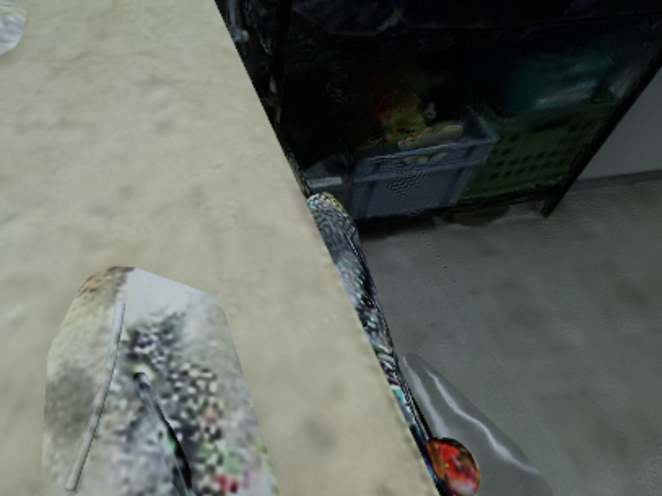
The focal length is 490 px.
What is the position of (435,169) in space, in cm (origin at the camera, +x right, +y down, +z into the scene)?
(23.6, -19.2, 127.6)

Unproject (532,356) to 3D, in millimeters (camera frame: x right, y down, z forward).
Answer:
(448, 254, 1274)

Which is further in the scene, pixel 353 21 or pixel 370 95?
pixel 370 95

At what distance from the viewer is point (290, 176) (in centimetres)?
19.0

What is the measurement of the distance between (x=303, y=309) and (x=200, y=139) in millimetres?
92

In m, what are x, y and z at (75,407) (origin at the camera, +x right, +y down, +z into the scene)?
(-0.066, 0.041, 0.115)

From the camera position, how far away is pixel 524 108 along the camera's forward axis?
126.0cm

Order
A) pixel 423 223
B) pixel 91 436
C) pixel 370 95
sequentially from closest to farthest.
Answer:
pixel 91 436 → pixel 370 95 → pixel 423 223

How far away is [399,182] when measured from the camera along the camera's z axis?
1.261 m

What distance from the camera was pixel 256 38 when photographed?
1.350m

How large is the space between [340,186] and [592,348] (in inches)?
27.83

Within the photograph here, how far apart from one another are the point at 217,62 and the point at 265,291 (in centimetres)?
14.2

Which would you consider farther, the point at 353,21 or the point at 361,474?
the point at 353,21

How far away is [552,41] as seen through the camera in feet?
4.072

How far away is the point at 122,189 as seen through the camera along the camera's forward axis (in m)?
0.172

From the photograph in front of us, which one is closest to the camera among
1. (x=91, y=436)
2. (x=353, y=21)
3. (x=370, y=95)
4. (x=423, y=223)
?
(x=91, y=436)

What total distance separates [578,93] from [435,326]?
63.5 centimetres

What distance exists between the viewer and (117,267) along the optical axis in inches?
5.76

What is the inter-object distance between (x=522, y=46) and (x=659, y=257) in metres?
0.740

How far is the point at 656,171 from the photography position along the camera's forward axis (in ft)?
5.713

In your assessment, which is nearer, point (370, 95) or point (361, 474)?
point (361, 474)

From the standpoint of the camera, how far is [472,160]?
1.287 m
